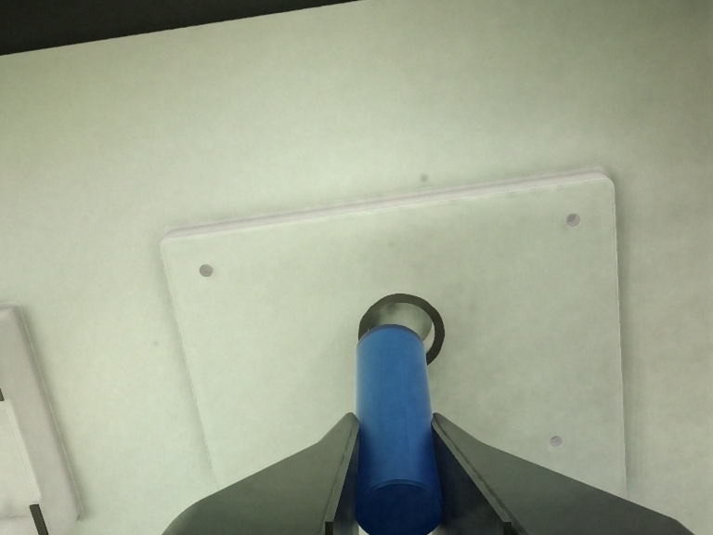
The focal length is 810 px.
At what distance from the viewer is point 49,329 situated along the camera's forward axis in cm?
21.5

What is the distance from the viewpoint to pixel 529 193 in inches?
7.60

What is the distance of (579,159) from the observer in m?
0.199

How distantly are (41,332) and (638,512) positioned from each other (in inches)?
6.49

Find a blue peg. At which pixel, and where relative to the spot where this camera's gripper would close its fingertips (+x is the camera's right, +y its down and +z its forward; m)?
(395, 358), offset (0.000, -0.017, 0.003)

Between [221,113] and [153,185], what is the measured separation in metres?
0.025

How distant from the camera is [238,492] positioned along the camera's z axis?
0.363ft

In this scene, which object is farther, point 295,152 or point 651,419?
point 651,419

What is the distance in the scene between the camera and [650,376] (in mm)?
219

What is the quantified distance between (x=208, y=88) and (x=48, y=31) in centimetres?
4.2

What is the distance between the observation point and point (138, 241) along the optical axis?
0.207 m

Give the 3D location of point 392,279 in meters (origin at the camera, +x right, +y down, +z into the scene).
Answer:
(0.009, 0.003, 0.201)

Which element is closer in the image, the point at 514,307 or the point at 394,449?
the point at 394,449

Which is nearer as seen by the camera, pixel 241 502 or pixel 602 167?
pixel 241 502

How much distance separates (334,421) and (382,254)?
0.048m

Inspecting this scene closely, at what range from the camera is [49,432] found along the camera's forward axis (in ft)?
0.728

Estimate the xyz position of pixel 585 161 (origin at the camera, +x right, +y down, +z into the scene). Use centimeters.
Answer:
(5.6, -2.6, 19.9)

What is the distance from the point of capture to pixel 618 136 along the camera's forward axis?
19.7cm
